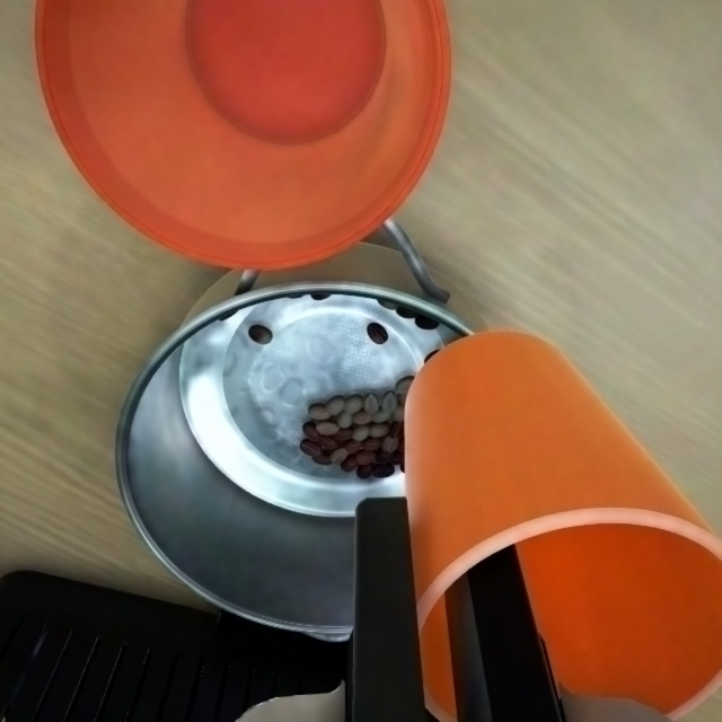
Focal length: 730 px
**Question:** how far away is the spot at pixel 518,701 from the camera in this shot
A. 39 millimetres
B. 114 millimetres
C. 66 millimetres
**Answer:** C

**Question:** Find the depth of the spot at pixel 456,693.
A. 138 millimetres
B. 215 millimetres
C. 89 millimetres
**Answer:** C

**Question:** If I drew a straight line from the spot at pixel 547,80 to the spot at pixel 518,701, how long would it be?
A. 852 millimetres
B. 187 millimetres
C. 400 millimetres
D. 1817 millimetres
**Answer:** B

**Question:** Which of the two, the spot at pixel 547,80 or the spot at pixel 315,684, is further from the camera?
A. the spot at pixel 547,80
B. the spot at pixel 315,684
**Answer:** B

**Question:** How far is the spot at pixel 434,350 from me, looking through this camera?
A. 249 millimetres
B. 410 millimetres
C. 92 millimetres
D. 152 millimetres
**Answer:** A

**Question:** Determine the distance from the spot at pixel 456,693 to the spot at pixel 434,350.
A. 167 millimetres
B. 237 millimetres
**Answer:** A

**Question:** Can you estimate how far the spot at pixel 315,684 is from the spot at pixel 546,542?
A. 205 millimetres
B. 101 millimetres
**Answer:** A

